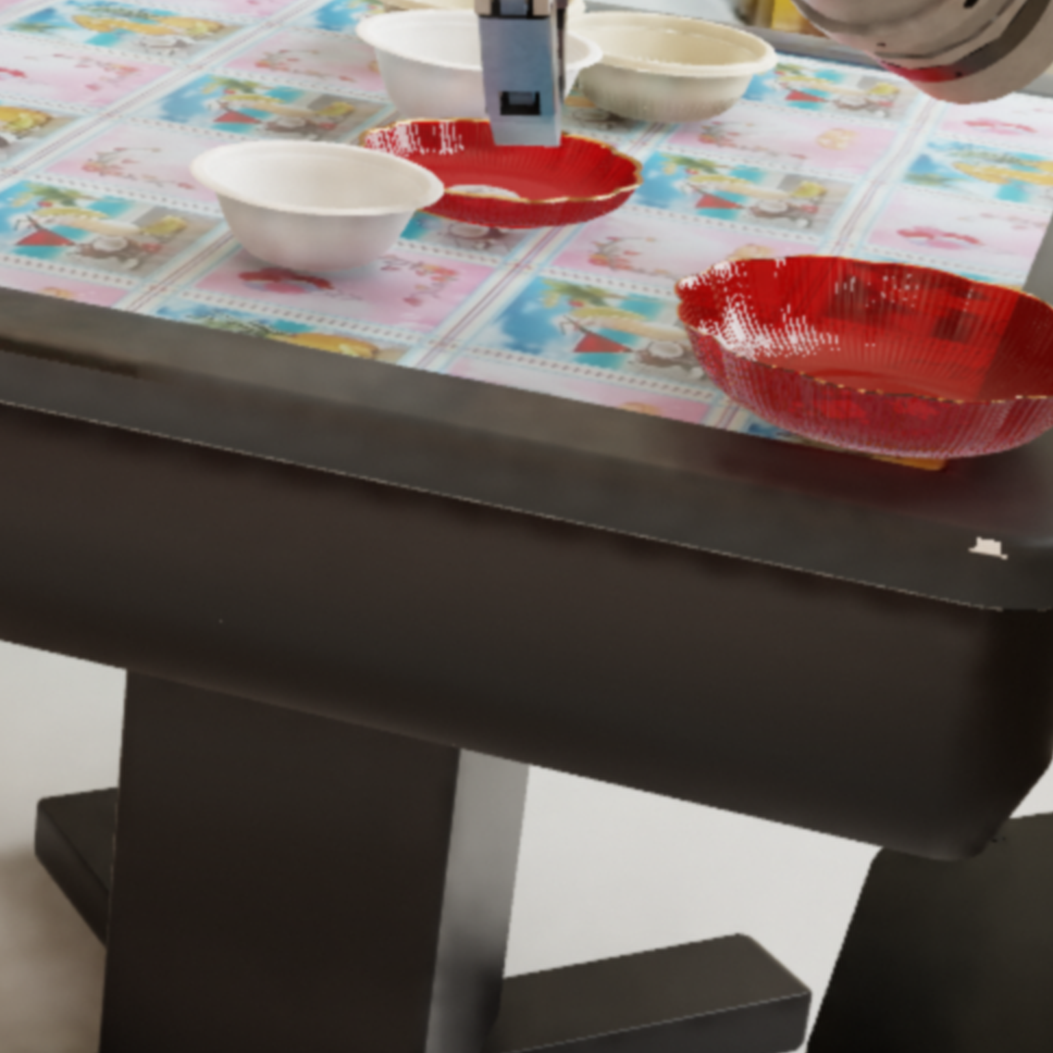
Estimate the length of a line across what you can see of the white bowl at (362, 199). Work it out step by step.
Real span ≈ 10.9 cm
Edge pixels: (219, 206), (428, 206)
Span in pixels = 428 − 219 = 209 px
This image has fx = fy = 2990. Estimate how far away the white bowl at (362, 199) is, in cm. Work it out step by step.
Distance = focal length × real span ÷ span in pixels = 2990 × 10.9 ÷ 209 = 155.9 cm
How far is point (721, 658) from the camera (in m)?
1.35
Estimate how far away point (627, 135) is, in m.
1.87
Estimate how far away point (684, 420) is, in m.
1.39
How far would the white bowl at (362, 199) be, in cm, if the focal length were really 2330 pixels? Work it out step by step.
Distance = focal length × real span ÷ span in pixels = 2330 × 10.9 ÷ 209 = 121.5 cm
